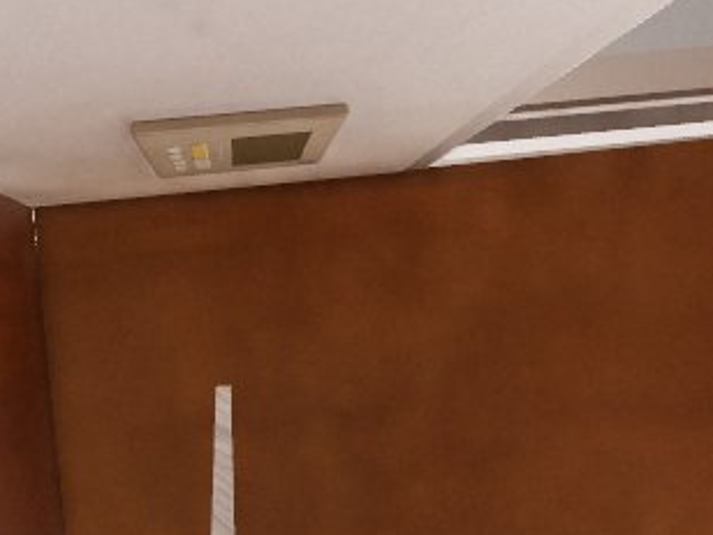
Q: Check which of pixel [21, 334] and pixel [285, 242] is farther from the camera. Reply in plain English.
A: Pixel [285, 242] is further.
Q: depth of pixel [457, 499]
In cm, please. Reply in plain English.
A: Estimated at 59.2 centimeters.
Q: I'm trying to figure out if pixel [218, 167] or pixel [420, 179] is closer to the camera. Which? Reply in plain English.
A: Pixel [218, 167] is the nearer one.
Q: please estimate depth for pixel [346, 385]
In cm, please. Reply in plain English.
A: About 58.3 centimeters.
Q: Give me the range from the camera to pixel [204, 68]. In cm, please. Reply in plain English.
A: That's 27.6 centimeters.
Q: How far is it from pixel [204, 68] over to pixel [285, 242]? In cm, please. Reply in plain English.
A: Approximately 31.7 centimeters.
Q: Please estimate how far pixel [457, 499] lies from pixel [218, 167]. In cm, please. Reply in plain English.
A: About 38.4 centimeters apart.
